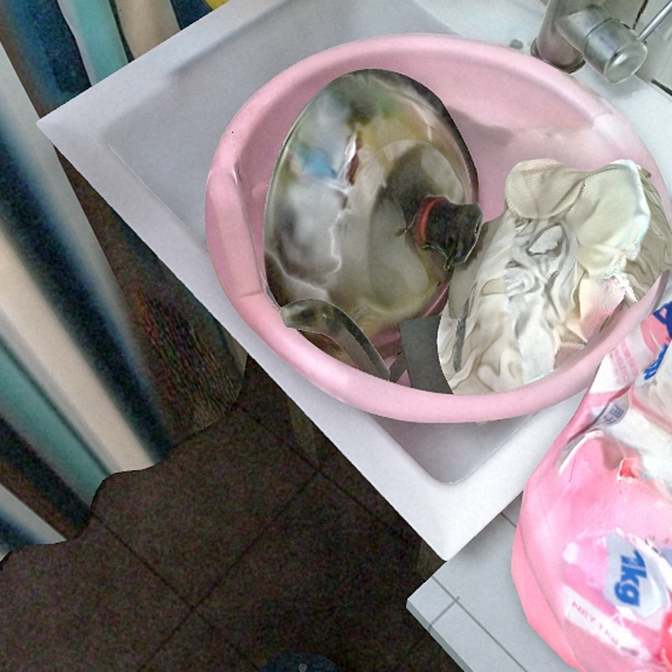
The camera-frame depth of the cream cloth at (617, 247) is 23.5 inches.
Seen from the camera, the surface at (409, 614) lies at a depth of 52.9 inches.
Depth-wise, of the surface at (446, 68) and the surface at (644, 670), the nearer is the surface at (644, 670).
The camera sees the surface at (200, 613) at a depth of 53.5 inches.
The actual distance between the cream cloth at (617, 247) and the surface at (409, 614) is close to 35.5 inches.
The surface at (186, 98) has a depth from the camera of 30.2 inches.
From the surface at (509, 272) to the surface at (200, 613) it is 36.4 inches.
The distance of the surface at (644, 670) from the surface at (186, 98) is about 23.0 inches.
